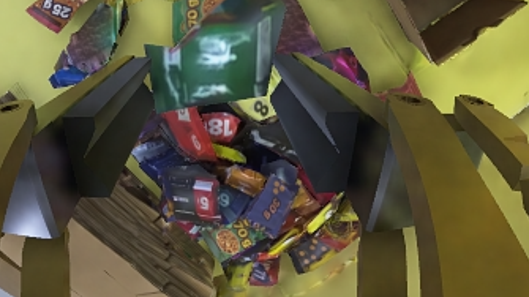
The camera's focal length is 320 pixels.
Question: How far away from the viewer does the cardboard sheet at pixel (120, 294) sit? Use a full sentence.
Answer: The image puts the cardboard sheet at pixel (120, 294) at a depth of 14.2 inches.

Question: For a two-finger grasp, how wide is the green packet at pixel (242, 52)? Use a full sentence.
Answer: A gripper closing on the green packet at pixel (242, 52) needs an opening of about 2.0 inches.

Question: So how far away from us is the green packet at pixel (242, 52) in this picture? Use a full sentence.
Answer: The distance between the lens and the green packet at pixel (242, 52) is 4.7 inches.

